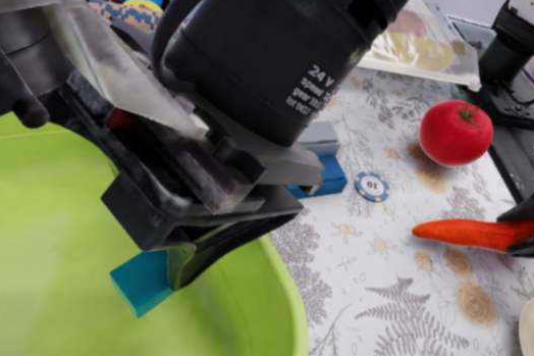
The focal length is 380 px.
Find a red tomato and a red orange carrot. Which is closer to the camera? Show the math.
Red tomato: at (472, 131), depth ≈ 41.4 cm
Red orange carrot: at (445, 230), depth ≈ 35.4 cm
Compare the depths: 35.4 < 41.4
Answer: red orange carrot
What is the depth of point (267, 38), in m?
0.114
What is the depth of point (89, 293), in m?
0.253
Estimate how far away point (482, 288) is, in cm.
35.5
